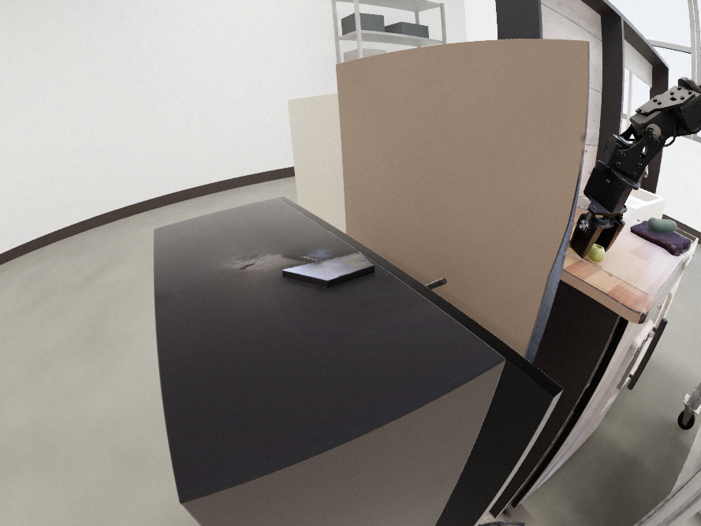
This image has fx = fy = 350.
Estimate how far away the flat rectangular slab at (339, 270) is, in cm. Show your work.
True size ≈ 6.5 cm
Edge pixels: (298, 280), (372, 263)
Size in pixels = √((372 − 298)² + (280 − 263)²) = 76 px
Distance from the camera = focal length × true size / size in pixels = 350 × 6.5 / 76 = 29.9 cm
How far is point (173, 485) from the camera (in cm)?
68.4
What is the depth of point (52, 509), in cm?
59.0
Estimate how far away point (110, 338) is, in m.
1.18
